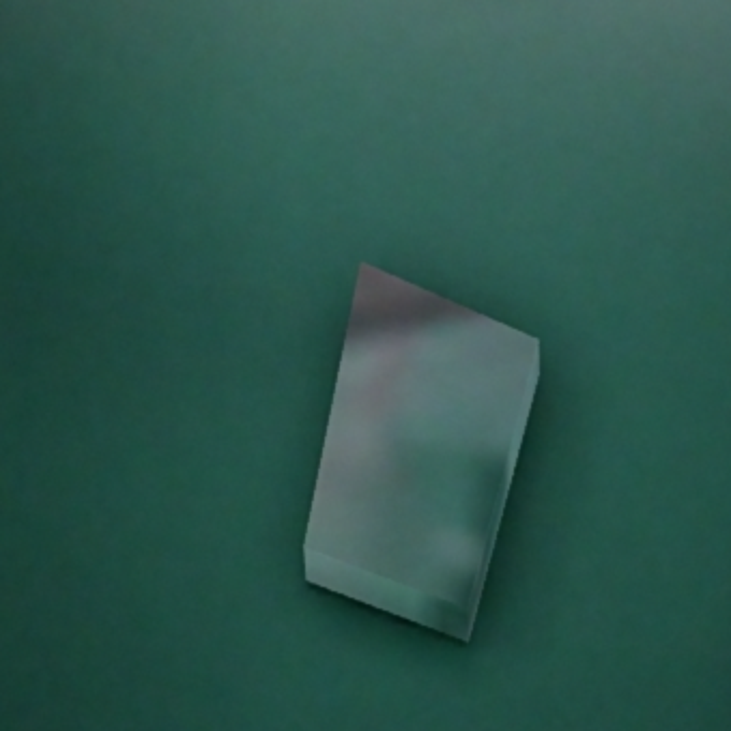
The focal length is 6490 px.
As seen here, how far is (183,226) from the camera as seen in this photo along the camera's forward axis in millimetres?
615

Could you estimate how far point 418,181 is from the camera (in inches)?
24.31

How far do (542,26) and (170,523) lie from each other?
0.071 metres

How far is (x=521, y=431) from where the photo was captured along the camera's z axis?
0.594 m

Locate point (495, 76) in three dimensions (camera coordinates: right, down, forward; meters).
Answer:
(0.013, -0.028, 0.626)

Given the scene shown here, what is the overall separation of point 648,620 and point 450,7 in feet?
0.260

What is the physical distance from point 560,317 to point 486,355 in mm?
13

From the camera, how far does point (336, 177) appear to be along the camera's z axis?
0.618 meters

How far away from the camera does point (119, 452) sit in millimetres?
597

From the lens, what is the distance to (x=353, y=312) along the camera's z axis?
0.600 m

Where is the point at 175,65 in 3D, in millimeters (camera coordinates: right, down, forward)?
(-18, -29, 629)

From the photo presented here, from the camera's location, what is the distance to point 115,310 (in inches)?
23.95

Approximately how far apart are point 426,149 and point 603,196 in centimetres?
1.8

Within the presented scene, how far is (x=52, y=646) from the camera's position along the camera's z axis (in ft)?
1.910
